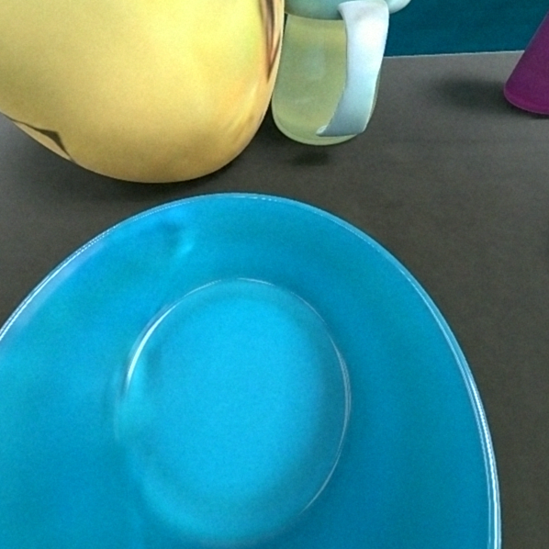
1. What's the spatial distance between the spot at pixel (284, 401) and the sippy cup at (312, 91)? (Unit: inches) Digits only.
6.8
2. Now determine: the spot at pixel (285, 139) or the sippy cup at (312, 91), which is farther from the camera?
spot at pixel (285, 139)
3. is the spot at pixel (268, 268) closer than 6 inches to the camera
Yep.
